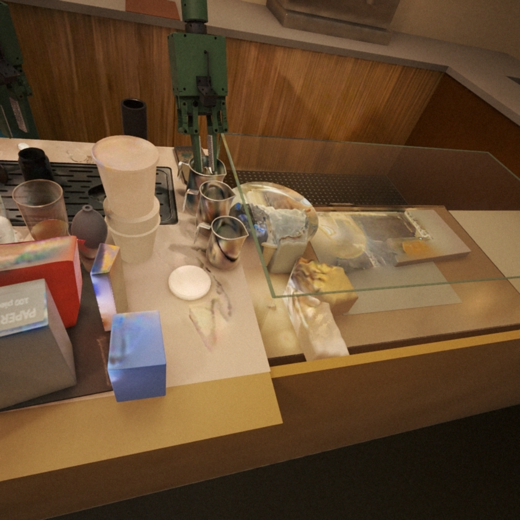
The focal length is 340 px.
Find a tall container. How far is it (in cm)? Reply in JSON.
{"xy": [141, 216], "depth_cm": 52.6}
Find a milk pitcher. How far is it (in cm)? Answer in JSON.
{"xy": [231, 237], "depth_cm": 64.9}
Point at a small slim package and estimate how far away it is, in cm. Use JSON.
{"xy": [107, 267], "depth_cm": 41.6}
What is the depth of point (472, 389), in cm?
101.4
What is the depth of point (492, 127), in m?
1.852
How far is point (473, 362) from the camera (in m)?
0.767
